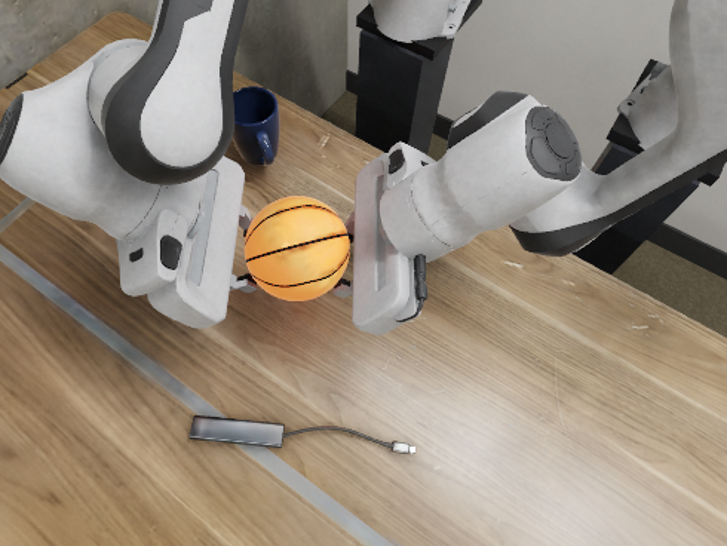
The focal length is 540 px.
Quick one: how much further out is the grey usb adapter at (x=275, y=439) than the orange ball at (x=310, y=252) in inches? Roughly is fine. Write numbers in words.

Four inches

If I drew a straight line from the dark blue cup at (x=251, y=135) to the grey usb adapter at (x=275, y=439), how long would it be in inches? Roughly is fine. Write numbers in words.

Sixteen inches

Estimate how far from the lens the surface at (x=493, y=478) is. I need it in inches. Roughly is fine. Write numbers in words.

Twenty-seven inches

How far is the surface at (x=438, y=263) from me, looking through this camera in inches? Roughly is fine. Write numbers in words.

Thirty-one inches

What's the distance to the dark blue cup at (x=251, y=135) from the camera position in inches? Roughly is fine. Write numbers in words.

Thirty-one inches

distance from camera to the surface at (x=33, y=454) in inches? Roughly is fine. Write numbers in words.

Twenty-six inches

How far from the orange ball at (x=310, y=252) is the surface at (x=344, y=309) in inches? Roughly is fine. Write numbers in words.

Eight inches

